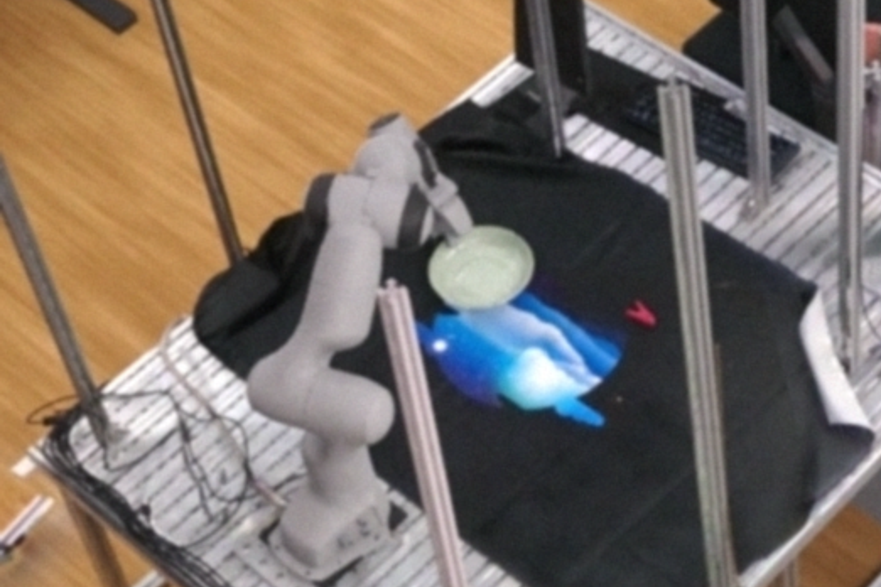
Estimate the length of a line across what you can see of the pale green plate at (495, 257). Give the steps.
Actual size ≈ 19.8 cm
Edge pixels: (435, 290), (527, 247)
Size in the image = √((527 - 435)² + (290 - 247)²) = 102 px
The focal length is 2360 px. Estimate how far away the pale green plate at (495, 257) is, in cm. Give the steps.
Depth = focal length × actual size / size in the image = 2360 × 19.8 / 102 = 458.1 cm
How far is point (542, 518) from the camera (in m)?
4.12
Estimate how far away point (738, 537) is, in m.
4.06
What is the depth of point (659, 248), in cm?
450.1
